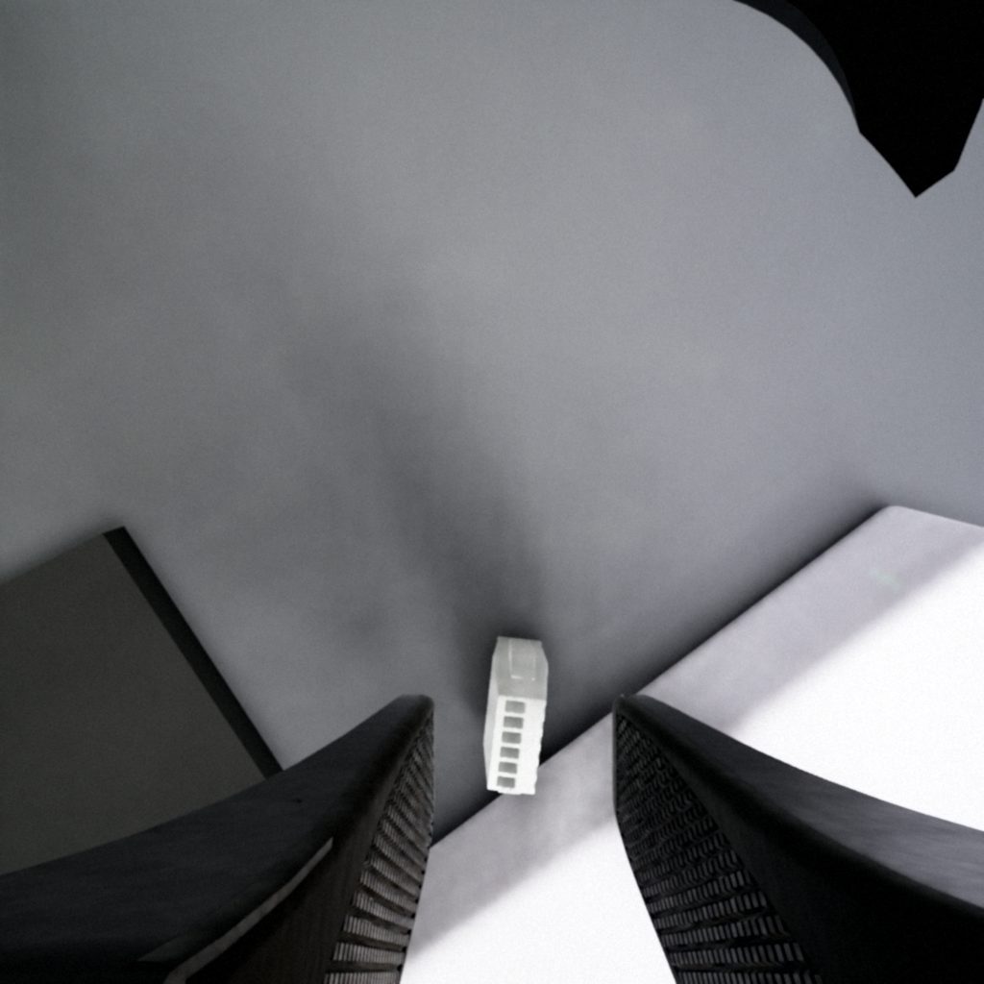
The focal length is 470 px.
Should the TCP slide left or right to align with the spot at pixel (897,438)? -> right
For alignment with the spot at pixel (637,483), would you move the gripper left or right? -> right
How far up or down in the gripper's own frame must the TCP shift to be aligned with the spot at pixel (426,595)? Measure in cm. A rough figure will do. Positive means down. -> -2
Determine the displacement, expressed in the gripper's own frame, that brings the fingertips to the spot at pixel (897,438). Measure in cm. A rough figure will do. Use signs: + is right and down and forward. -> (9, -6, 2)
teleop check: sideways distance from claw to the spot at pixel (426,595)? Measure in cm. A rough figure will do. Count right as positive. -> -2
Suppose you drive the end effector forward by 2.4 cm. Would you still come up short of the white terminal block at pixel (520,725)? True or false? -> False.
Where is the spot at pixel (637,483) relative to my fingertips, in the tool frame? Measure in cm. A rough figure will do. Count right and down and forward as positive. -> (3, -5, 3)
